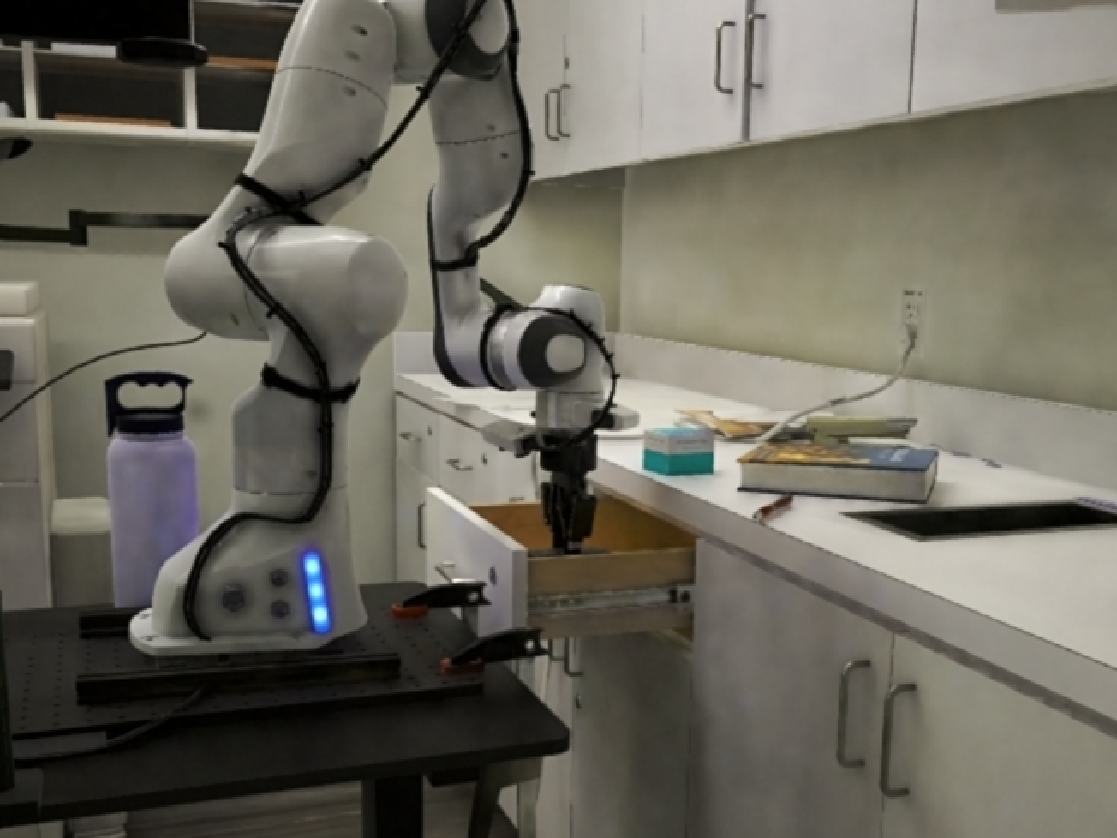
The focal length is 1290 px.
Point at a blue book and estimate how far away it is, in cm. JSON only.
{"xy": [842, 465], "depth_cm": 160.9}
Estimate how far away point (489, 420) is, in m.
2.456
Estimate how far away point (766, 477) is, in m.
1.649
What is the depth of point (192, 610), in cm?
118.9
